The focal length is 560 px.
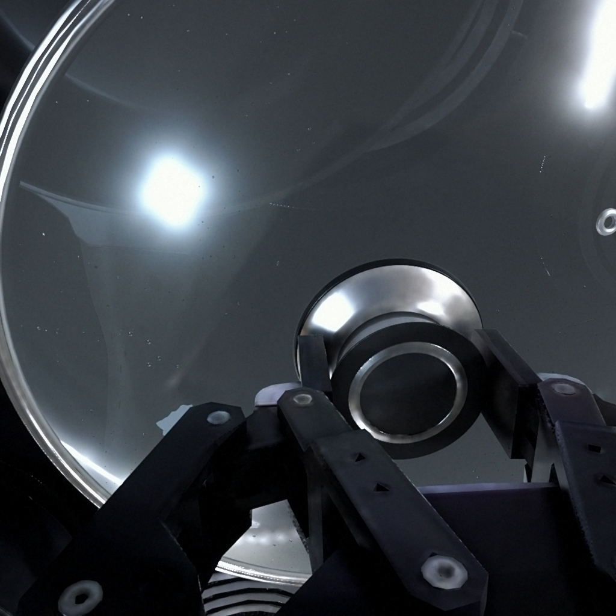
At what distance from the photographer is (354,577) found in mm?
81

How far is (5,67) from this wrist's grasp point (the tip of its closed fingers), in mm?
228

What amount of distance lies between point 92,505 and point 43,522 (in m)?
0.040

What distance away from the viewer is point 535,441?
5.24 inches

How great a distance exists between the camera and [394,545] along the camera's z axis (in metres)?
0.077

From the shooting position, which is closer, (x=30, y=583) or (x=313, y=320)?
(x=313, y=320)

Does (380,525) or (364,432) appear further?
(364,432)

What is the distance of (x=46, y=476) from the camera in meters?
0.376

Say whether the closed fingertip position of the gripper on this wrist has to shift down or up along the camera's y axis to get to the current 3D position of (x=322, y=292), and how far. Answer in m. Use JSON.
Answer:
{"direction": "up", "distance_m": 0.020}

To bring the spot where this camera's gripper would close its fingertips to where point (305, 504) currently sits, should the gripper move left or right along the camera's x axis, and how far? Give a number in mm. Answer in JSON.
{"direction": "left", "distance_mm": 28}

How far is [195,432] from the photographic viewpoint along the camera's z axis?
0.112 metres

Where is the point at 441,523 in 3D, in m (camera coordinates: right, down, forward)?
(0.019, 0.031, 0.081)

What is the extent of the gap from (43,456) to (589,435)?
360 mm

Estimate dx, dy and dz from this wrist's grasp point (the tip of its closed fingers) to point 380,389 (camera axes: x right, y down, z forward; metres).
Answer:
(-0.007, 0.007, -0.019)

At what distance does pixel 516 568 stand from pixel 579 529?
0.035 feet

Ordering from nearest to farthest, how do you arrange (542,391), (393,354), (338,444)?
(338,444)
(542,391)
(393,354)

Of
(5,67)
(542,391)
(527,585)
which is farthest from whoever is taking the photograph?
(5,67)

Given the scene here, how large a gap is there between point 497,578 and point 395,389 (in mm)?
76

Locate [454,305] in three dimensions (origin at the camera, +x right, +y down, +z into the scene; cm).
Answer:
(4.4, -0.1, 16.9)

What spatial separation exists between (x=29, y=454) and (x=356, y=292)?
0.302 m

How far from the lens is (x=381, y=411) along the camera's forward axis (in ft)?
0.516

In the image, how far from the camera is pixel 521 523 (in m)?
0.090

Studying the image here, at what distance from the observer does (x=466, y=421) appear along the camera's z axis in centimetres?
16.2

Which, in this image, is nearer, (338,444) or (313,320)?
(338,444)

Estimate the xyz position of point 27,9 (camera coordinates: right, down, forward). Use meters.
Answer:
(-0.128, -0.137, 0.255)

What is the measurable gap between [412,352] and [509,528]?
0.066 metres

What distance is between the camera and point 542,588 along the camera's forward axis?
0.255 ft
